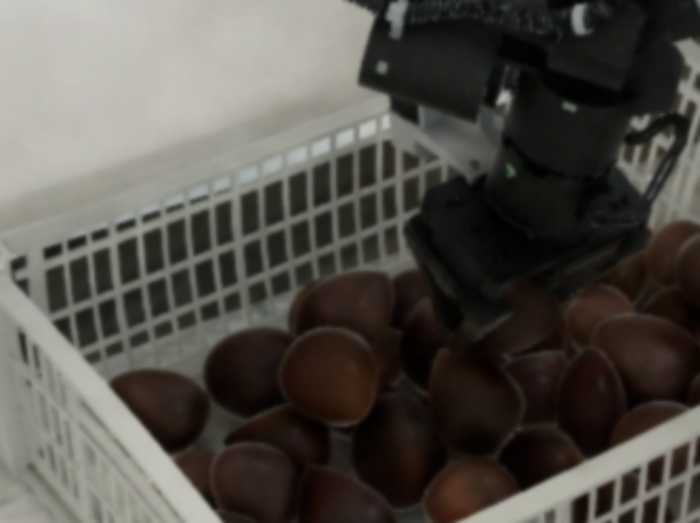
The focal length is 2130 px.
Length of the straight line joining the surface at column 350, row 368 and the brown nut at column 698, row 269? Roughly is fine.
=> It's about 8 inches.
Estimate depth: the brown nut at column 698, row 269. Roughly is fine.
=> That's 46 inches.
Could you estimate how far the surface at column 326, row 393 is from the camera? Roughly is fine.
=> Its depth is about 43 inches.
Measure the surface at column 282, row 389 to the surface at column 326, row 393, straight line. Roughly is fine.
=> ~1 inch
Give an estimate of the distance between the surface at column 80, row 442 and the surface at column 261, row 456. Roughly is fine.
=> I'd say 4 inches.
Find the depth of the surface at column 350, row 368. Roughly is fine.
=> Estimated at 43 inches.
